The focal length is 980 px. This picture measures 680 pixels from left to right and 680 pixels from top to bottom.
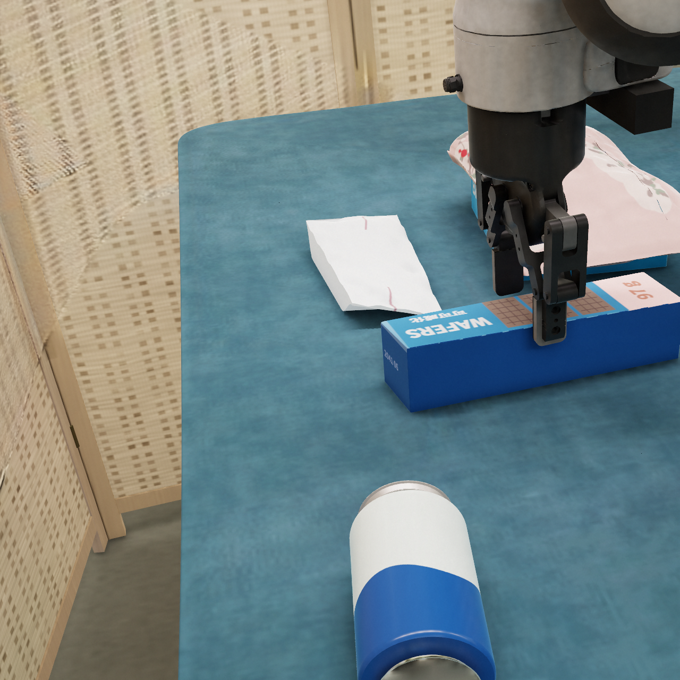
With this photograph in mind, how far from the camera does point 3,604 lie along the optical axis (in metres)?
1.282

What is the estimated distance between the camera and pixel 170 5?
1.295 meters

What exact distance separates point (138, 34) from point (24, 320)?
44.7 cm

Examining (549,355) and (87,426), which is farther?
(87,426)

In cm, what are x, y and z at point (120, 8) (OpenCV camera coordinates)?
(-28.7, -43.4, 128.3)

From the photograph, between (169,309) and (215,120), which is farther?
(169,309)

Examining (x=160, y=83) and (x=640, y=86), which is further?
(x=160, y=83)

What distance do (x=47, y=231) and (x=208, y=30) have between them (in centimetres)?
37.0

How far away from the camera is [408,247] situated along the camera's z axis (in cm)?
88.4

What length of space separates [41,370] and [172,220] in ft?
1.002

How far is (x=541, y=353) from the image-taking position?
2.297 ft

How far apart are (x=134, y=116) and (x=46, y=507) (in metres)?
0.587

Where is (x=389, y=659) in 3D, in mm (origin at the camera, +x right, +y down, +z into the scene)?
(23, 147, 452)

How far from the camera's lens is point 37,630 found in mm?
1380

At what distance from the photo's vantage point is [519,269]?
2.402ft

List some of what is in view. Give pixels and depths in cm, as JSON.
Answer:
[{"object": "white paper bag", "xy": [355, 262], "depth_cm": 85.3}]

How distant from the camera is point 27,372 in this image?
1.434 metres

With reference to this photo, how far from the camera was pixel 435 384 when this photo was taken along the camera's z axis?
693 mm
